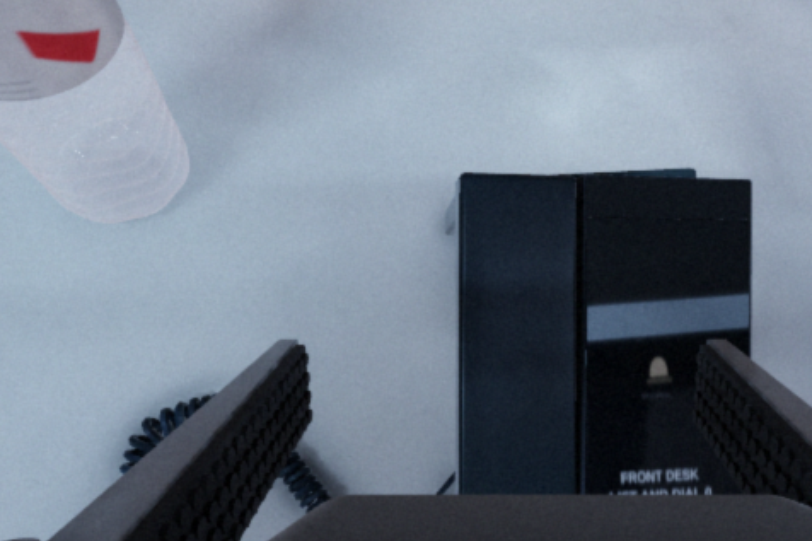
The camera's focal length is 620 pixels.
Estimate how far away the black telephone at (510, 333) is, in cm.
23.6
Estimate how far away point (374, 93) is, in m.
0.364
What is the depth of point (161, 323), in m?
0.290
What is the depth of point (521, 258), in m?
0.233
